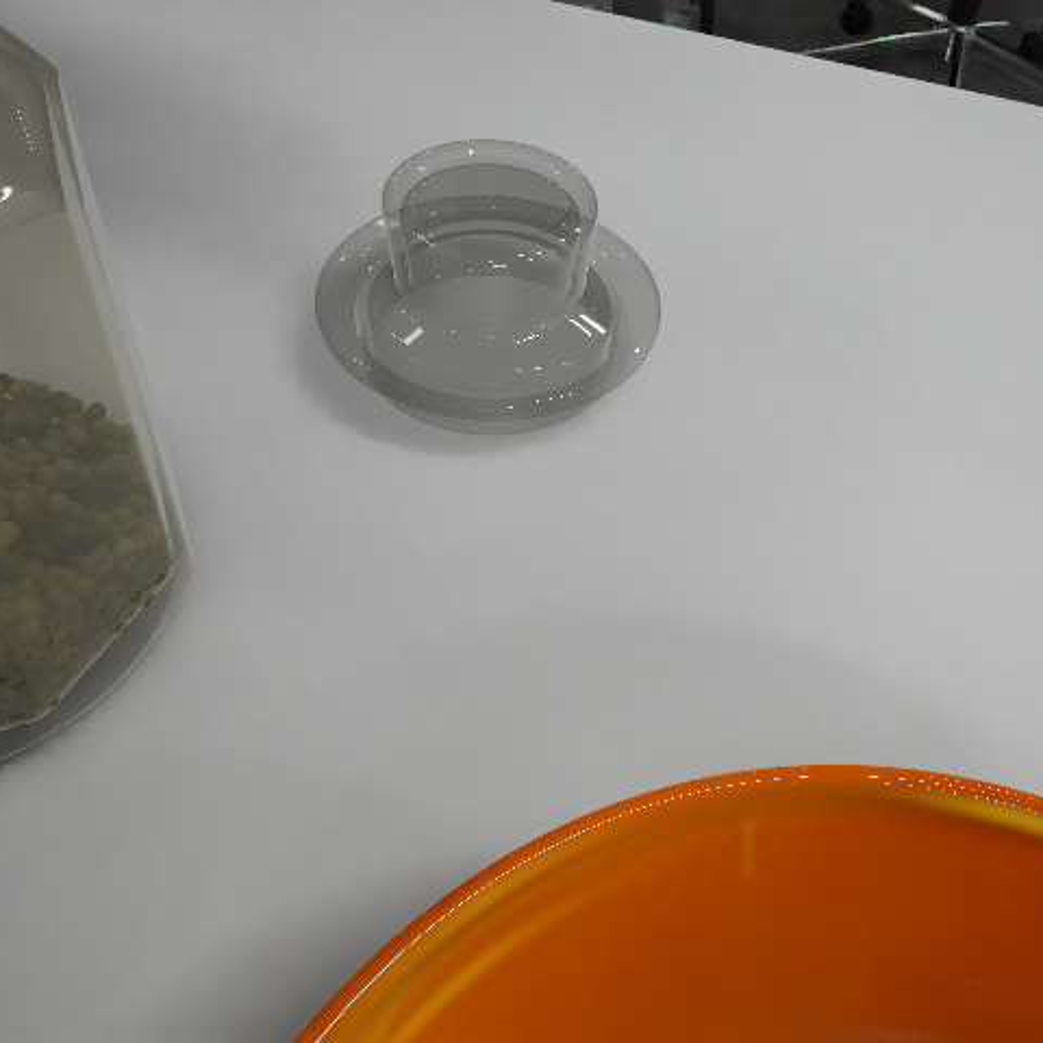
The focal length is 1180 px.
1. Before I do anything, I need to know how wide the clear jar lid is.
7.7 cm
